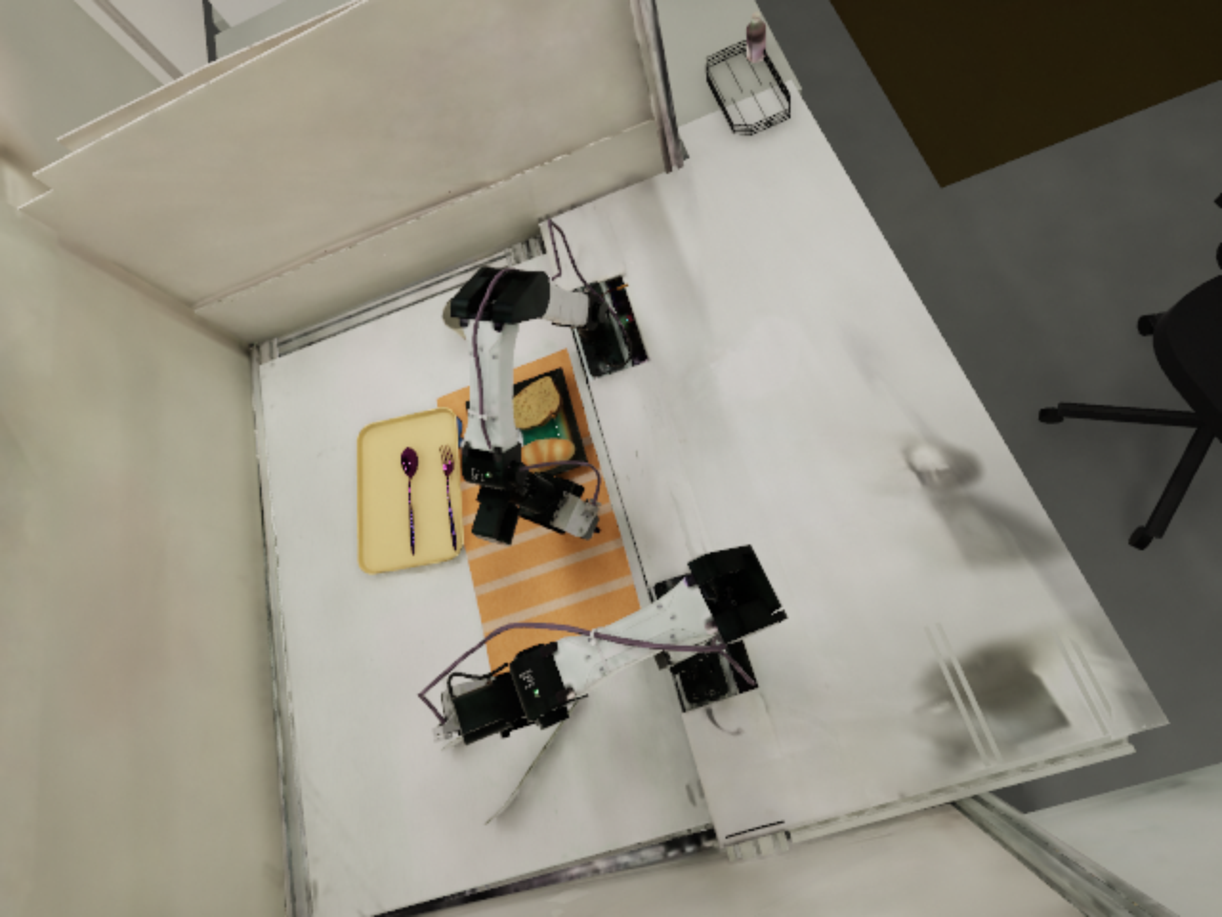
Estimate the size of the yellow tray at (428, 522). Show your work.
Real span ≈ 31.2 cm
Edge pixels: (403, 414), (411, 567)
Span in pixels = √((411 − 403)² + (567 − 414)²) = 153 px
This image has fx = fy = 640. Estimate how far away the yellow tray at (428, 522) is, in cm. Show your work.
Depth = focal length × real span ÷ span in pixels = 640 × 31.2 ÷ 153 = 130.5 cm
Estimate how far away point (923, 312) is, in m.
1.125
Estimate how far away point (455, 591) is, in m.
1.179
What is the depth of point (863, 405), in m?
1.103
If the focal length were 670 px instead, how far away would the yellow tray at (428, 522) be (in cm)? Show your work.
Depth = focal length × real span ÷ span in pixels = 670 × 31.2 ÷ 153 = 136.6 cm
